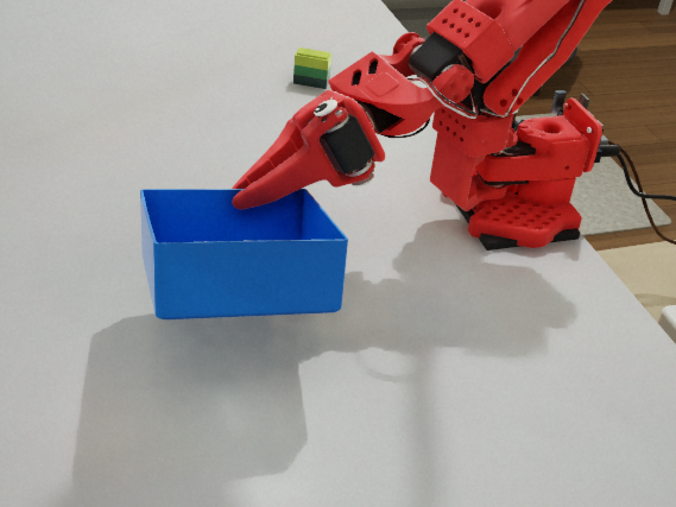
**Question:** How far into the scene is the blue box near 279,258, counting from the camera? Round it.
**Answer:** 53 cm

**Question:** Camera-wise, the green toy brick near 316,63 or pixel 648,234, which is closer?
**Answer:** the green toy brick near 316,63

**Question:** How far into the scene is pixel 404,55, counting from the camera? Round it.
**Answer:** 65 cm

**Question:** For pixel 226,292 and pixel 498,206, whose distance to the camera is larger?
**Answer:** pixel 498,206

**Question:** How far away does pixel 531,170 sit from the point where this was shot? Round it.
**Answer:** 71 cm

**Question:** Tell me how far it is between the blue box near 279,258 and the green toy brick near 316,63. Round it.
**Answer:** 39 cm

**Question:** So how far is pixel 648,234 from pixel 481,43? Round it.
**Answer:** 174 cm

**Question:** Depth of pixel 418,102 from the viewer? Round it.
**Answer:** 61 cm

